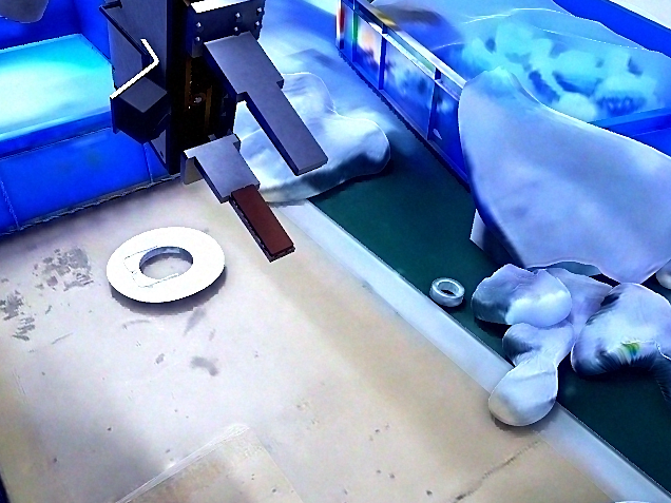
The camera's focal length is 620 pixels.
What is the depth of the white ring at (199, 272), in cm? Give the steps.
Actual span ~ 12.7 cm
Edges: (108, 278), (222, 250)
Span in pixels = sqrt((222 - 108)**2 + (278 - 250)**2) = 117 px
Depth = focal length * actual span / span in pixels = 620 * 12.7 / 117 = 67.3 cm
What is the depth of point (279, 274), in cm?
69.7
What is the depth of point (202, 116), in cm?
35.5
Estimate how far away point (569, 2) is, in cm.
109.9
